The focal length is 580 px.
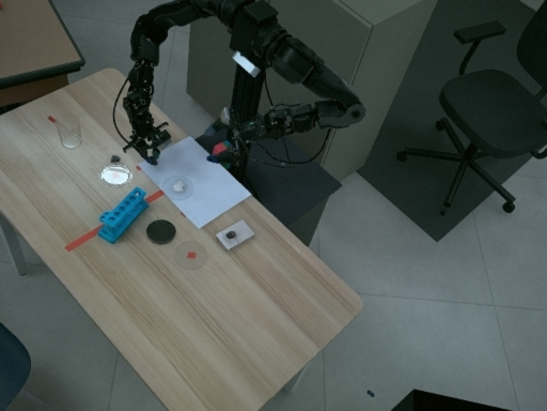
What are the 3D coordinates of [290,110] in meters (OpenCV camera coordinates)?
(0.045, -0.255, 1.572)

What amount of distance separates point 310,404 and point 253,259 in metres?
0.833

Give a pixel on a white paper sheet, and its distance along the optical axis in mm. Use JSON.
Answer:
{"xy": [207, 206], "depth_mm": 1752}

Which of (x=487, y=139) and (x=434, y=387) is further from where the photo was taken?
(x=487, y=139)

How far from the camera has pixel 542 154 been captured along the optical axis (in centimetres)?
256.4

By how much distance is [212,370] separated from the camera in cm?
146.2

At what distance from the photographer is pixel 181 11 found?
158.6 centimetres

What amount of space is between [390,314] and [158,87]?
1.656 metres

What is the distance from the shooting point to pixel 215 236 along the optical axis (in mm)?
1698

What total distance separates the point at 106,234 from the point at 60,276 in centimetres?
16.5

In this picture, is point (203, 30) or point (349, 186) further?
point (349, 186)

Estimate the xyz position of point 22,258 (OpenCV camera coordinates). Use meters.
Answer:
(-0.966, 0.204, 2.243)

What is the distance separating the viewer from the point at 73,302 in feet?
7.541

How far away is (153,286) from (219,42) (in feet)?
4.527

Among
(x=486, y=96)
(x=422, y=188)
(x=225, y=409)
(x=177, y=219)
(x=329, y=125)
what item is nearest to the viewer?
(x=225, y=409)

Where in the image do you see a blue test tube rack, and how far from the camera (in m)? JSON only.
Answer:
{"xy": [130, 209], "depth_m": 1.618}

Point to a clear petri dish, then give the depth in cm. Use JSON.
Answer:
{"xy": [191, 258], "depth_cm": 163.8}

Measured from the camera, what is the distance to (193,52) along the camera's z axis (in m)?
2.776

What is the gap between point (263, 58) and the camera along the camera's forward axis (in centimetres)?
150.5

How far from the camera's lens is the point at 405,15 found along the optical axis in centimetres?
204.8

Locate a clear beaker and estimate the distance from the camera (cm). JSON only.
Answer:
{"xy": [67, 119], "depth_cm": 177.8}
